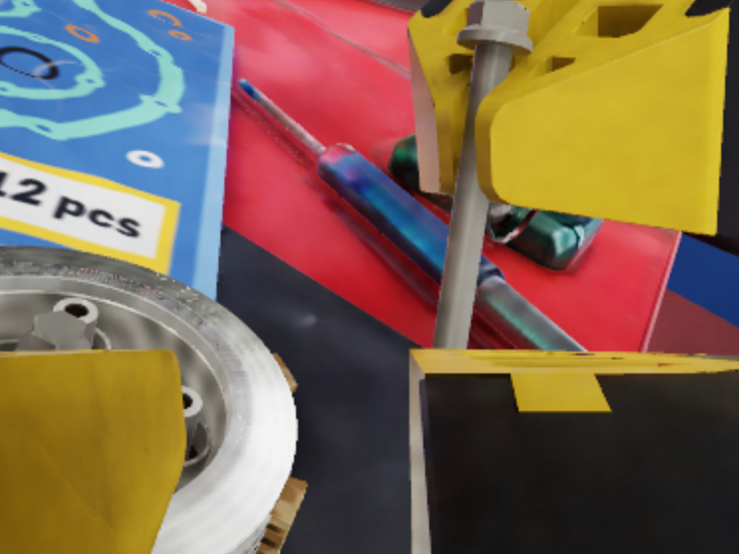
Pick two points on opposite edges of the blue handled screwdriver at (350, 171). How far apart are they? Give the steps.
True size ≈ 2.1 cm
Opposite edges: (333, 190), (363, 157)
Apparent size = √((363 − 333)² + (190 − 157)²) = 45 px
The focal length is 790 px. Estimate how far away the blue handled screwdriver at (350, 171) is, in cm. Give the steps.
Depth = focal length × true size / apparent size = 790 × 2.1 / 45 = 36.9 cm
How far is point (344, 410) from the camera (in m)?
0.25
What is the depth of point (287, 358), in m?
0.26
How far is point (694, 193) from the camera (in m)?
0.12
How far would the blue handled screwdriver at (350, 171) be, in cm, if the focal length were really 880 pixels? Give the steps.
Depth = focal length × true size / apparent size = 880 × 2.1 / 45 = 41.1 cm
